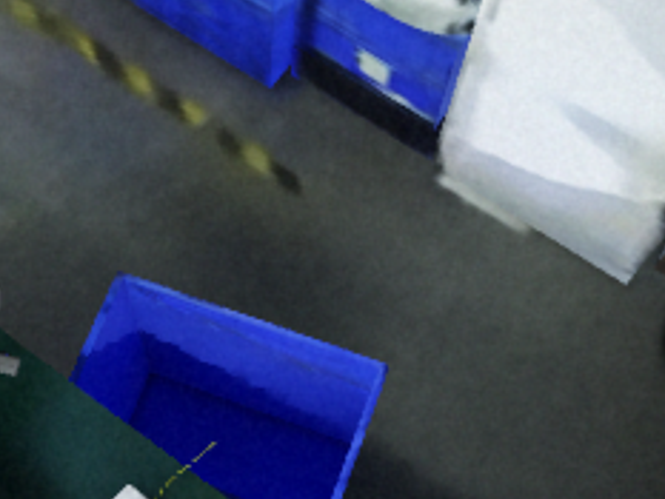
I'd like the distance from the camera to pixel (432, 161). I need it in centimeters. 276 centimetres
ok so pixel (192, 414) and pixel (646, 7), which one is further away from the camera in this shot pixel (192, 414)
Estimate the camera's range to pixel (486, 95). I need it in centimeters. 239 centimetres
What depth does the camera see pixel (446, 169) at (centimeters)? 275 centimetres
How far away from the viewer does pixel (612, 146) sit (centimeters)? 228 centimetres
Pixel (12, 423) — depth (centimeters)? 173 centimetres
